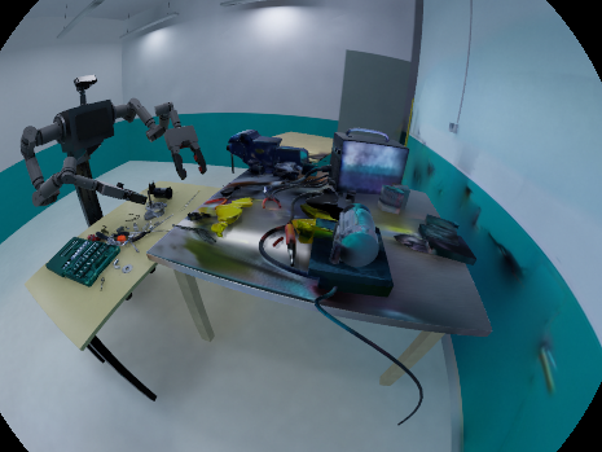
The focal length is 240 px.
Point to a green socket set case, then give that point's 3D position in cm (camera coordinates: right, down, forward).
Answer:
(104, 258), at (-83.4, 13.3, 75.5)

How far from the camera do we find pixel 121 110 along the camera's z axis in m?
1.097

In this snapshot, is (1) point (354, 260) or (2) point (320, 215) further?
(2) point (320, 215)

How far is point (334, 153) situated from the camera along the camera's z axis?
132.6cm

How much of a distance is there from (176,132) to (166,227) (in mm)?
519

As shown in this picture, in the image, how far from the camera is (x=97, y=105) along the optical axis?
87.3cm

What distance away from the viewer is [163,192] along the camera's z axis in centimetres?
121.2

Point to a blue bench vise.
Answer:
(263, 148)

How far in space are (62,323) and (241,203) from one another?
3.109 feet

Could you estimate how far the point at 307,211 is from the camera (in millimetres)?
1087

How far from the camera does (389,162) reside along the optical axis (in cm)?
123.9

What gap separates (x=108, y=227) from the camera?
3.167ft

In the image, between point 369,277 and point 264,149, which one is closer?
point 369,277

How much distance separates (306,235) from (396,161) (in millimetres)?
764

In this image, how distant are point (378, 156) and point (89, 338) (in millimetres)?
1507

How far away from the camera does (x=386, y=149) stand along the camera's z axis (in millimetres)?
1195

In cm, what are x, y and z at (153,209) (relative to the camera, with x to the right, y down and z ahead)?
(-75.8, -9.1, 105.5)

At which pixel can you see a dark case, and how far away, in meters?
[447,245], 0.925 meters

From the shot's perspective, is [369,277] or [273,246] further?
[273,246]

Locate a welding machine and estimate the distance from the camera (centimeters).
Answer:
[356,165], 122.9 centimeters

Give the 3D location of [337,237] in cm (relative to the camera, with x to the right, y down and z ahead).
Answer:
(11.2, 3.6, 72.8)
